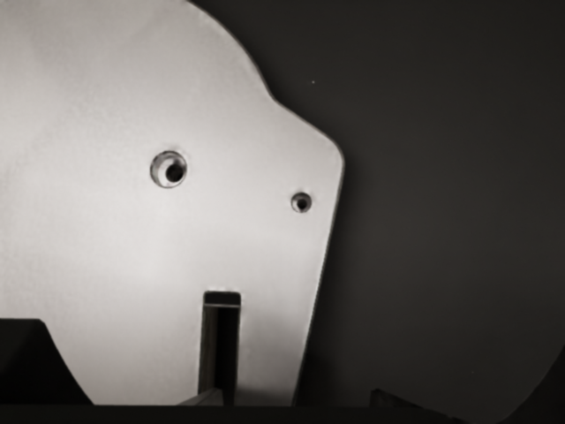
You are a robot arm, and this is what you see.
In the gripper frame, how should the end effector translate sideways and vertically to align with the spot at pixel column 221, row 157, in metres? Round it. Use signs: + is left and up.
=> 0.03, 0.06
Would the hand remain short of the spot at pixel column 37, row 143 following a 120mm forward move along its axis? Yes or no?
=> No
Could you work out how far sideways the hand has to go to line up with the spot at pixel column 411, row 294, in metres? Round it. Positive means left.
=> -0.04
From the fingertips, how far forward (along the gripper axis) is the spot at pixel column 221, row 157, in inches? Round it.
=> 2
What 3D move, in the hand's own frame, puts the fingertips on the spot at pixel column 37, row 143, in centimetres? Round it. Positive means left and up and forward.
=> 9, 6, 6
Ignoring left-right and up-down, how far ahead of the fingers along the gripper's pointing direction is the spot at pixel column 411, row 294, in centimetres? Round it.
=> 4
